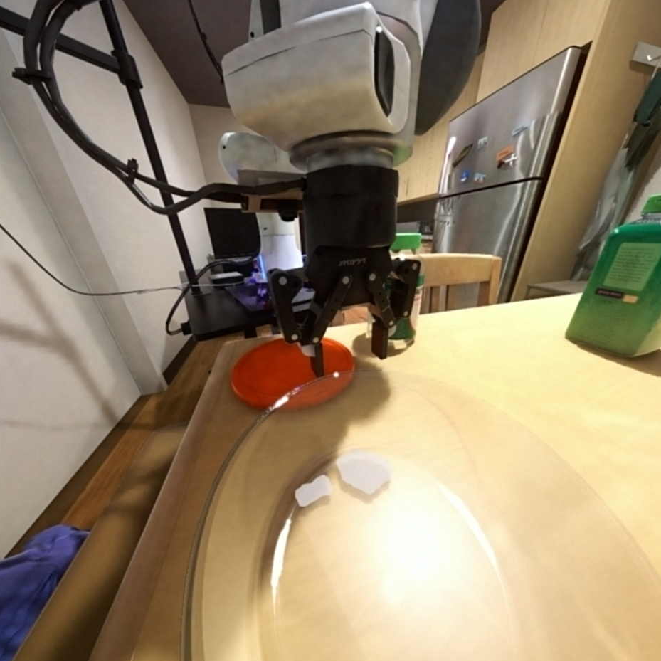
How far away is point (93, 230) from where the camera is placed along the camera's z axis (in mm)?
1075

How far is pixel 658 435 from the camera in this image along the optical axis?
0.17 meters

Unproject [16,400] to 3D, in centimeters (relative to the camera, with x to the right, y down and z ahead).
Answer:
(-112.4, 25.0, 81.3)

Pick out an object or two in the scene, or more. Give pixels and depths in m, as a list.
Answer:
- green container [657, 268]: 0.238 m

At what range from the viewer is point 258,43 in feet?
0.26

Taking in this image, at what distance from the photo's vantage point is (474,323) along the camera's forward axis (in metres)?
0.40

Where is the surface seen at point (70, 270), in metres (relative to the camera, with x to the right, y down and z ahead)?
(-1.243, -0.291, 1.074)

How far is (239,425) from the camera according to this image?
0.677 ft

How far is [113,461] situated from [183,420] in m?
0.29

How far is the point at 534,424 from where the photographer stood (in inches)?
7.45

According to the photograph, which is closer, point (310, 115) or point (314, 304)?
point (310, 115)

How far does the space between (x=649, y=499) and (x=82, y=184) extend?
6.064 ft

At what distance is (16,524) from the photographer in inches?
30.39

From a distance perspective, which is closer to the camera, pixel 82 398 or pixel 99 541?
pixel 99 541

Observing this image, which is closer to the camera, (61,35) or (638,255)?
(638,255)

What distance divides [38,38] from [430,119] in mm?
292

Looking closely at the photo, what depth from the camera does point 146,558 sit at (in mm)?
125

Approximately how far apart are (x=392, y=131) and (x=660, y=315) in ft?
1.32
